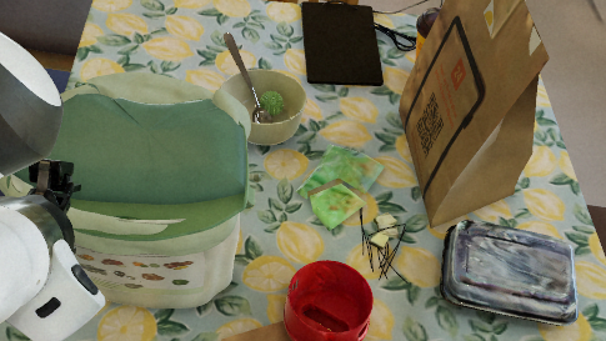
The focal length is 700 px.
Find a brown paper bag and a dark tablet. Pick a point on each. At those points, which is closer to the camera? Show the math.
Brown paper bag: pixel (475, 85), depth: about 100.7 cm
Dark tablet: pixel (342, 60), depth: about 136.2 cm
Depths: 100.7 < 136.2
Answer: brown paper bag
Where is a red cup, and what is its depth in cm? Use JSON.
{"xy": [327, 314], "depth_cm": 98.0}
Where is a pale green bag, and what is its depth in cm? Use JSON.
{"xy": [181, 93], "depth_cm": 87.6}
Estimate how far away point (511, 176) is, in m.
1.154
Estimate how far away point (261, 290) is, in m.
1.009
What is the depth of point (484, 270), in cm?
100.9
